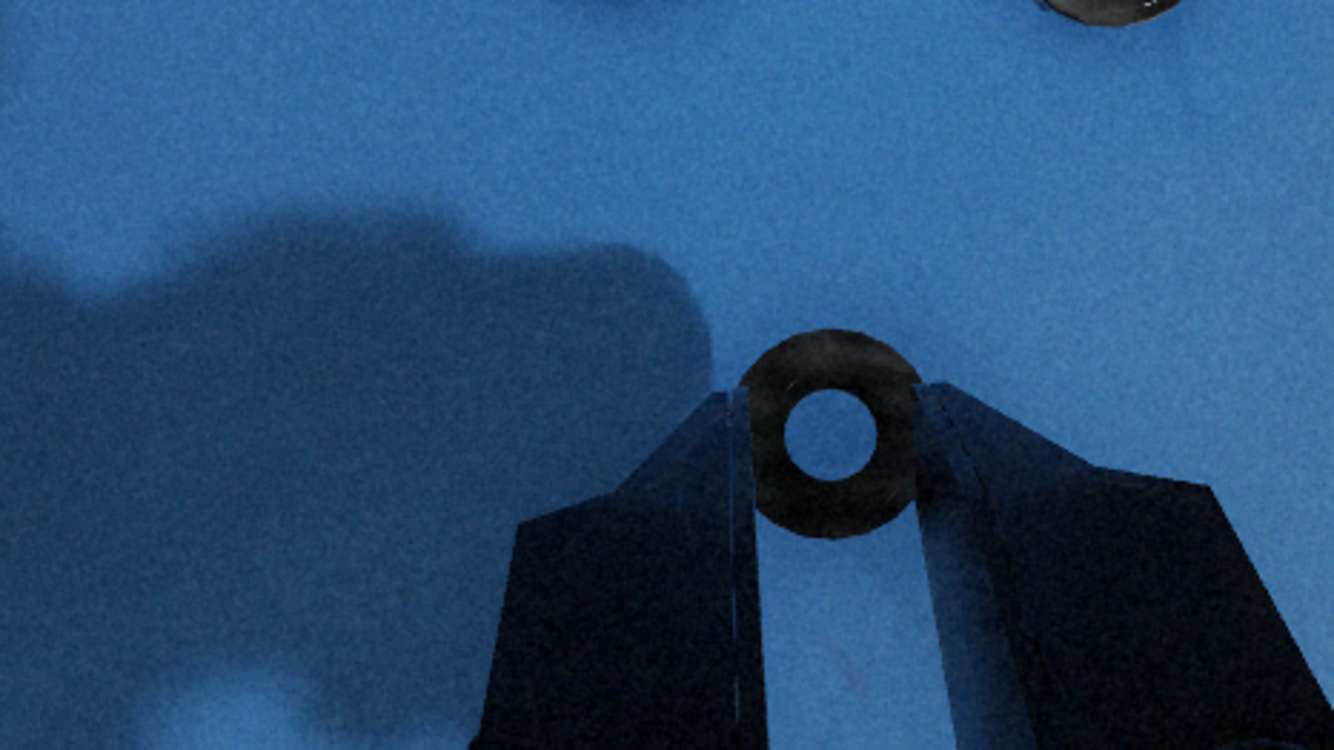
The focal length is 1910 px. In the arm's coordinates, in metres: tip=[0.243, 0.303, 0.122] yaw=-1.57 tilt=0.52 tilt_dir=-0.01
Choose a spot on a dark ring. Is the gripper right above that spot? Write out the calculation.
Dark ring: at (1129, 1)
Where the gripper would land: (815, 459)
Offset right in the picture ≈ 0.028 m
Offset up in the picture ≈ 0.036 m
Picture right, in the arm's axes = (cos(yaw), sin(yaw)) = (cos(-1.57), sin(-1.57)) = (0.001, -1.000)
Picture up, in the arm's axes = (-sin(yaw), cos(yaw)) = (1.000, 0.001)
Move = offset right · picture right + offset up · picture up = 0.028 · (0.001, -1.000) + 0.036 · (1.000, 0.001) = (0.036, -0.028) m
Target = tip + move = (0.243, 0.303) + (0.036, -0.028) = (0.279, 0.275) m
Length of the move = √(0.036² + (-0.028)²) = 0.046 m
Lined up (within 0.02 m)? 0.046 ≥ 0.02, so no
